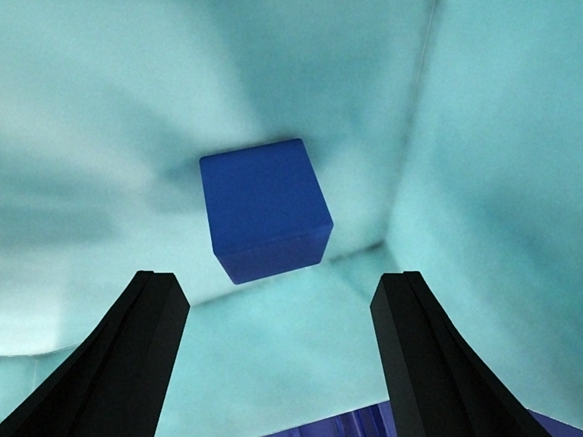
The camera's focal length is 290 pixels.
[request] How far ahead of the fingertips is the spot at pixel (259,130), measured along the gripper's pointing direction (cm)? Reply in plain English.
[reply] 1.8 centimetres or so.
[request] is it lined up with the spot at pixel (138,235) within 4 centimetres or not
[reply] No.
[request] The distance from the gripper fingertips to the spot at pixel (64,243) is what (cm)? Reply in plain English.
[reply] About 8.4 centimetres from the spot at pixel (64,243).
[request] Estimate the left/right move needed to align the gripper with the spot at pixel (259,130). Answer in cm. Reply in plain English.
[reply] Approximately 0.5 centimetres to the left.
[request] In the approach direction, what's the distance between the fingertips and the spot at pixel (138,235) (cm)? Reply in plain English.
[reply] Still 1.8 centimetres.
